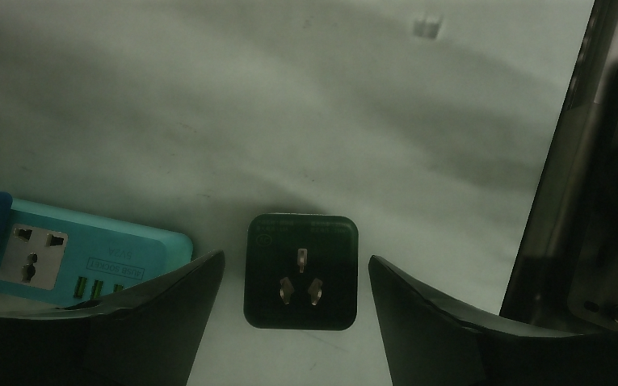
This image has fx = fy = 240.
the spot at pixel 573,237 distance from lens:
177 millimeters
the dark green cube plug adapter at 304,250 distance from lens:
121 millimeters
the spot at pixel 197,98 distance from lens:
186 millimeters
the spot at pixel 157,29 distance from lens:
190 millimeters
